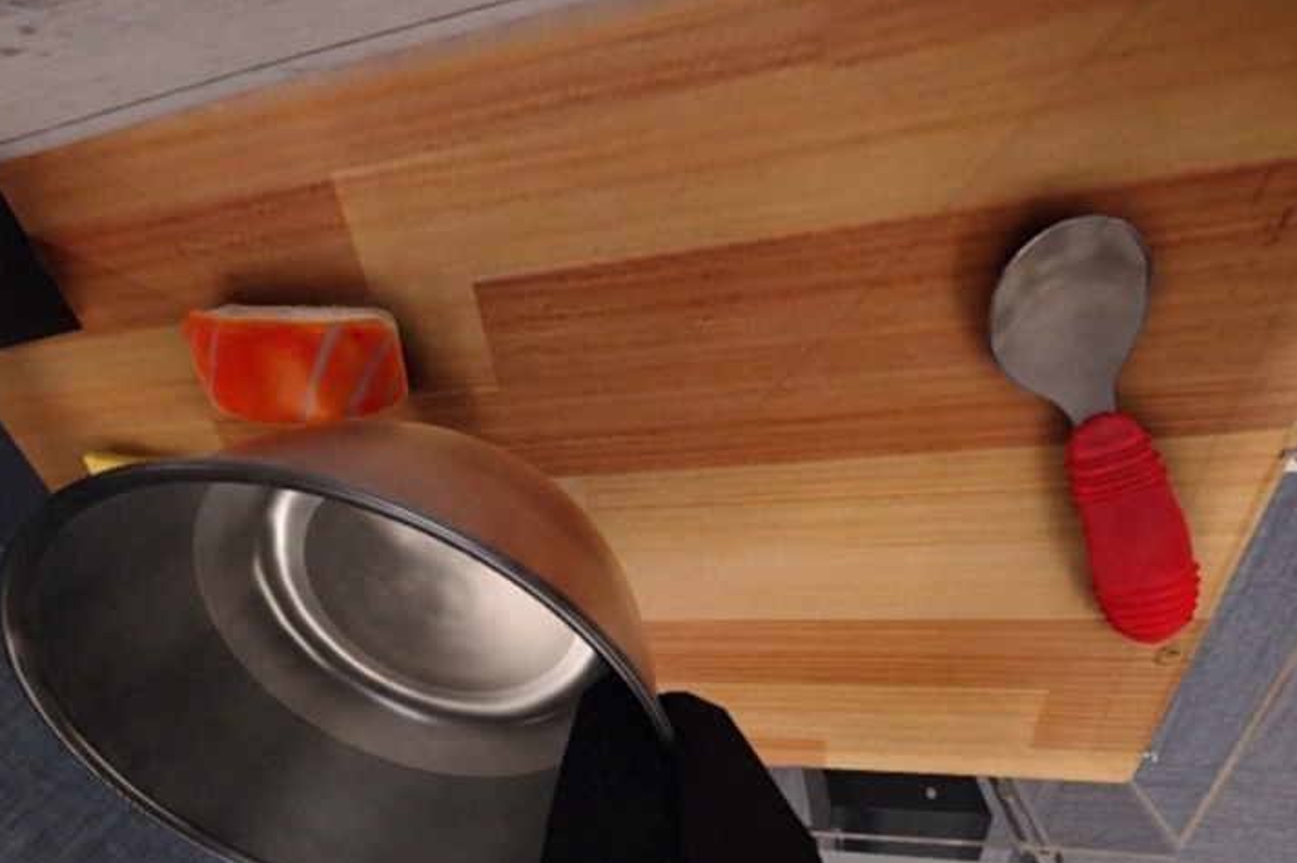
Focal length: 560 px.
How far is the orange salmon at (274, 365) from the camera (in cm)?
14.8
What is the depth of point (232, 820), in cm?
12.5
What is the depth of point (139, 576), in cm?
10.8
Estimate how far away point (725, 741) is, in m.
0.086
